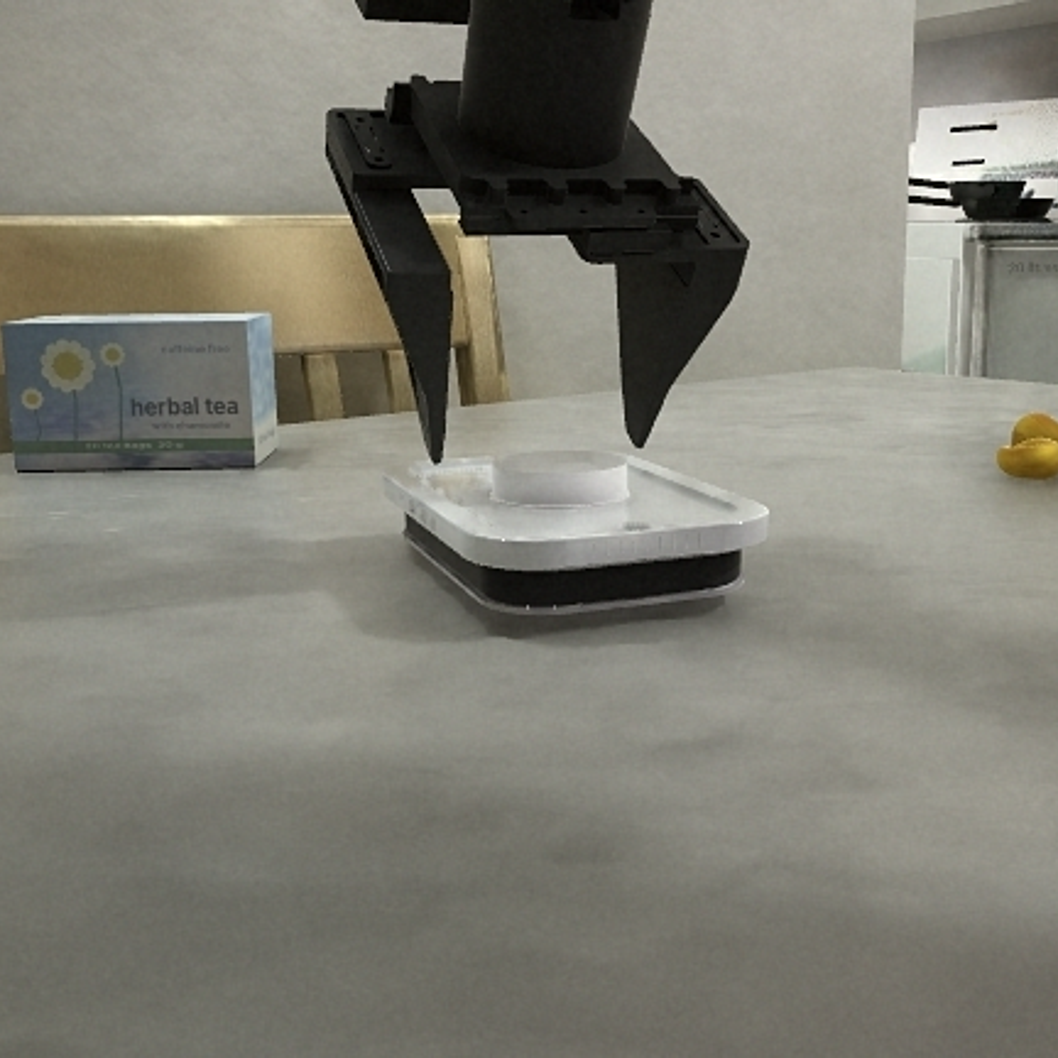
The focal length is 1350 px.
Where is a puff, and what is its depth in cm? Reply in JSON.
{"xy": [1032, 456], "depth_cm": 66.6}
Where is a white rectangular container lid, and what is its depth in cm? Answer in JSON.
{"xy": [652, 527], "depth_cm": 42.4}
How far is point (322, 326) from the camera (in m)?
0.975
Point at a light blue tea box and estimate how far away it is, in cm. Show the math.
Pixel: (128, 373)
Edges: (7, 395), (274, 390)
Span in the image = √((274 - 7)² + (395 - 390)²) = 267 px
Physical span ≈ 13.8 cm
Distance from the camera = focal length × physical span / span in the image = 1350 × 13.8 / 267 = 69.8 cm
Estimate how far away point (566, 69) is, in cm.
41.5
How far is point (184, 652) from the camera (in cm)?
40.7
